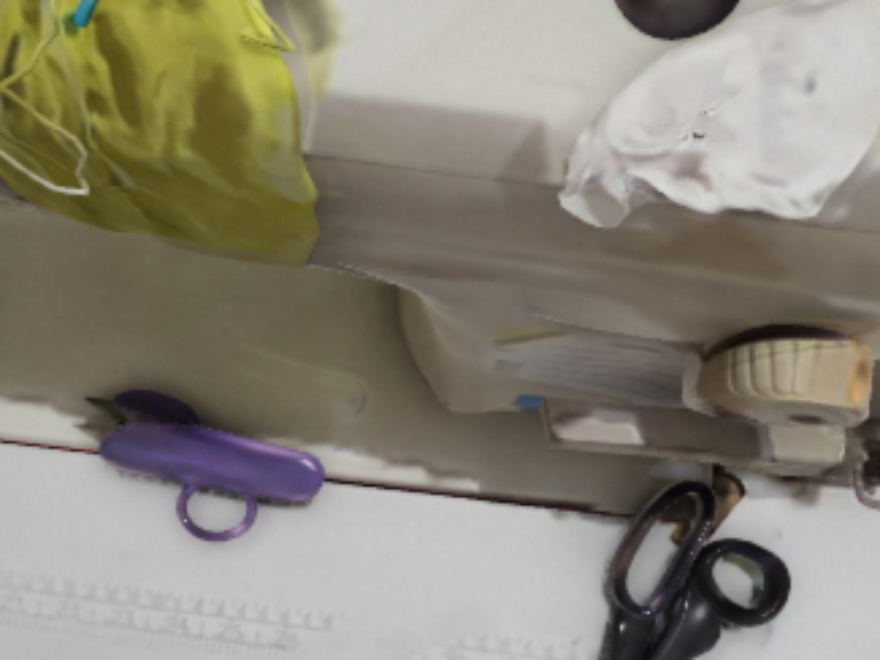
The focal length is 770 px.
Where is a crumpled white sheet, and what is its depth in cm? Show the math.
Position in the image: (775, 101)
Edges: (710, 32), (772, 213)
Apparent size = √((772 − 710)² + (213 − 32)²) = 191 px
Real size ≈ 3.8 cm
Distance = focal length × real size / apparent size = 770 × 3.8 / 191 = 15.3 cm
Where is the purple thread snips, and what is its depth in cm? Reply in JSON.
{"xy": [177, 431], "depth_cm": 35.8}
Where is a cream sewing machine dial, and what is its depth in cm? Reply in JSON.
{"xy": [786, 396], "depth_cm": 22.2}
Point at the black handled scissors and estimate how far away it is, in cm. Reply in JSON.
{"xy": [699, 599], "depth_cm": 34.6}
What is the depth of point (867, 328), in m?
0.223
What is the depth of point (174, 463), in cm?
35.6
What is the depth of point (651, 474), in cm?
36.7
